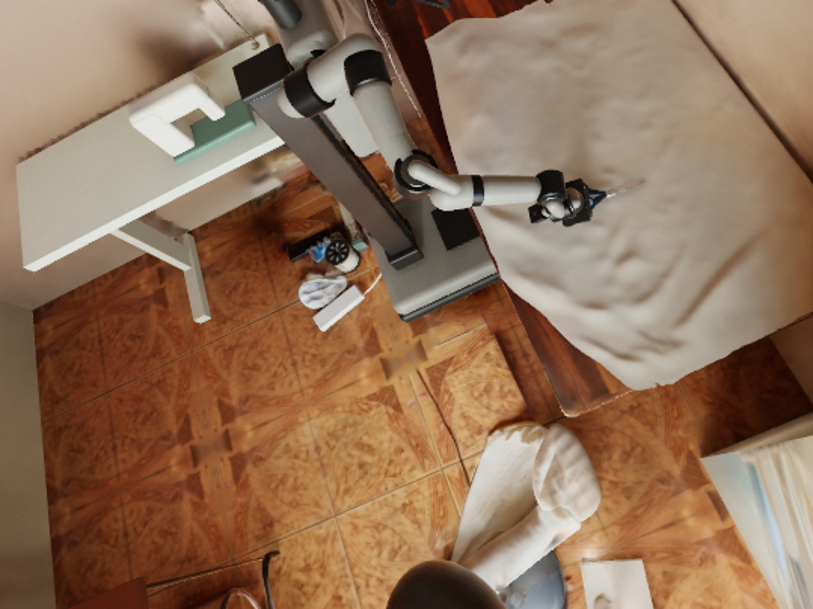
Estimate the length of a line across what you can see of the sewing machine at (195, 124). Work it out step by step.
True size ≈ 23.6 cm
Opposite edges: (172, 80), (209, 150)
Size in the image = √((209 − 172)² + (150 − 80)²) = 79 px
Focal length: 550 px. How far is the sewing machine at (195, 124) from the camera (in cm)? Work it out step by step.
Depth = focal length × true size ÷ size in the image = 550 × 23.6 ÷ 79 = 164.3 cm
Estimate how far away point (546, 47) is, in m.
1.558
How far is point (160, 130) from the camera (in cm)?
168.0
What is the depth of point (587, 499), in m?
1.782
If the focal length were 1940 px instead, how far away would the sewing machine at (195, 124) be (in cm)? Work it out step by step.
Depth = focal length × true size ÷ size in the image = 1940 × 23.6 ÷ 79 = 579.5 cm
